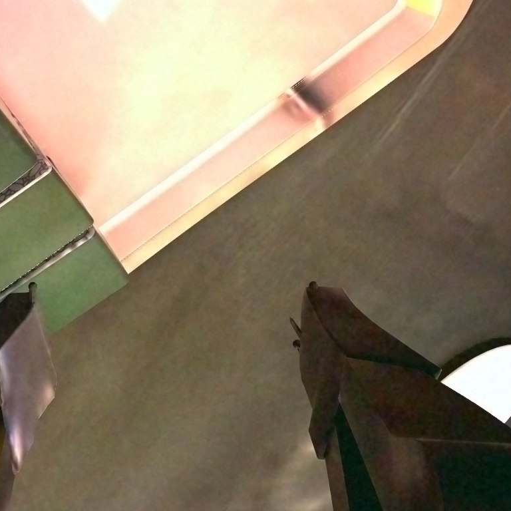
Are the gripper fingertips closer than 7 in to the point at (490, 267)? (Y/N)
N.
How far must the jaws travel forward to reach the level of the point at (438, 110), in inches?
6 in.
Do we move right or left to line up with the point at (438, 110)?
Right.
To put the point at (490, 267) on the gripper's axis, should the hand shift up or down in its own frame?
Down.
